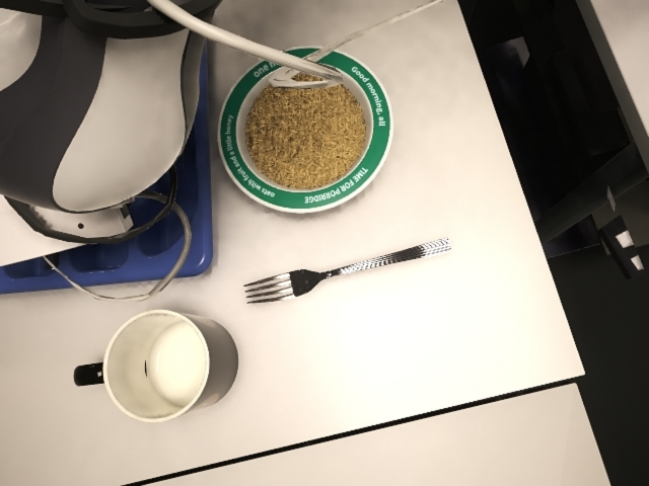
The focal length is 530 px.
How much distance separates the camera from the ribbed fork at (x=297, y=277)?
Answer:
0.517 m
Give the depth of the rice at (x=345, y=144) relative to the camera.
Answer:
0.507 m
Tell me if the surface at (x=401, y=409) is farther away than the surface at (x=487, y=36). Reply YES or NO.
Answer:
NO
Compute the depth of the surface at (x=471, y=147) in camera coordinates.
Answer:
0.526 m
The surface at (x=82, y=327) is how far from the camera?
Answer:
0.535 m
